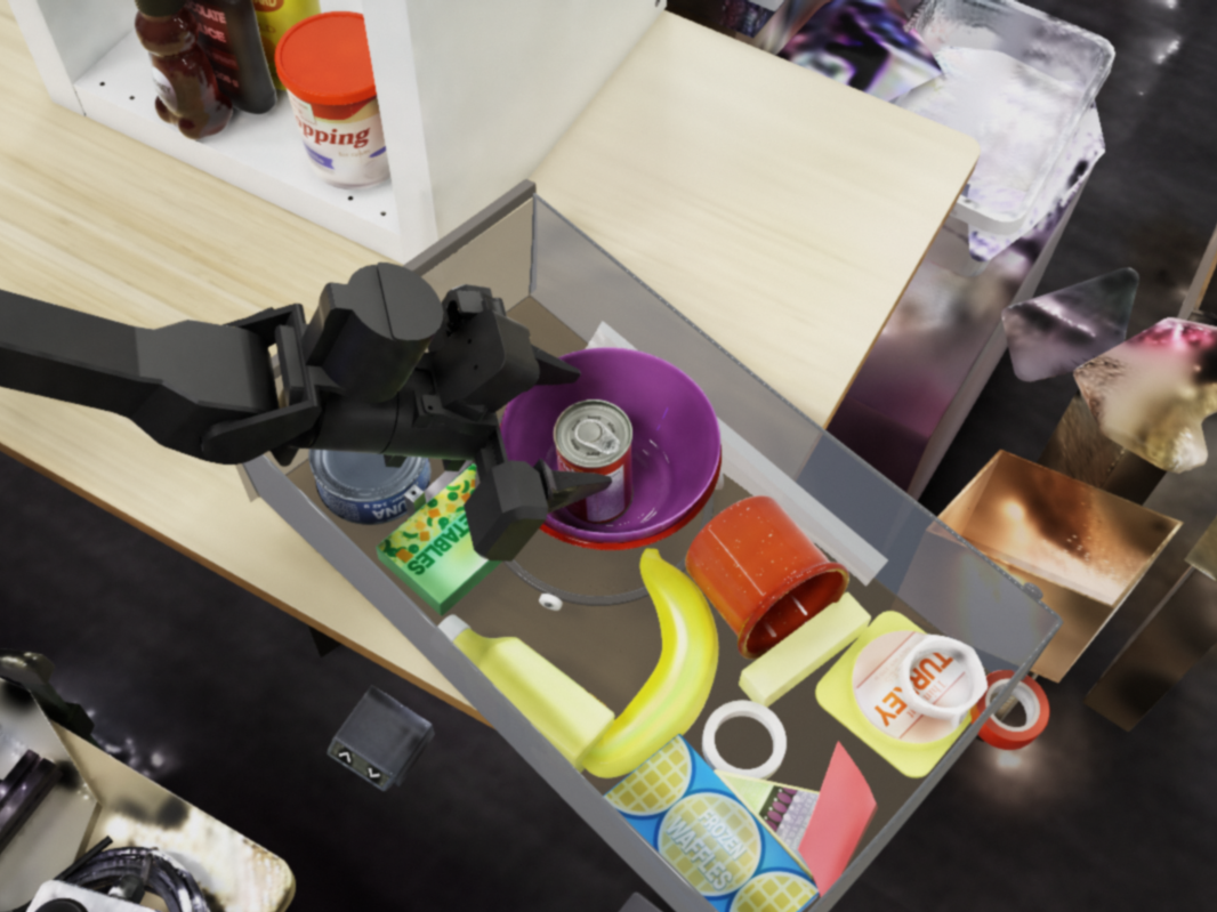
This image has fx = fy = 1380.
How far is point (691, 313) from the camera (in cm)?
112.9
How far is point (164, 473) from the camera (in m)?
1.029
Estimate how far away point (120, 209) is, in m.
1.160
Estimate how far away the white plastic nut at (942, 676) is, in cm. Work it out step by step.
Real span ≈ 5.8 cm
Opposite edges: (916, 710), (968, 646)
Span in pixels = √((968 - 916)² + (710 - 646)²) = 82 px
Depth = focal length × real span / span in pixels = 1380 × 5.8 / 82 = 97.6 cm
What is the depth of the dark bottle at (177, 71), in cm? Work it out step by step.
Real span ≈ 4.9 cm
Opposite edges: (153, 82), (207, 59)
Span in pixels = √((207 - 153)² + (82 - 59)²) = 59 px
Depth = focal length × real span / span in pixels = 1380 × 4.9 / 59 = 114.6 cm
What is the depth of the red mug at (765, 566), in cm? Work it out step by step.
Real span ≈ 8.0 cm
Opposite edges: (712, 604), (808, 536)
Span in pixels = √((808 - 712)² + (604 - 536)²) = 118 px
Depth = focal length × real span / span in pixels = 1380 × 8.0 / 118 = 93.6 cm
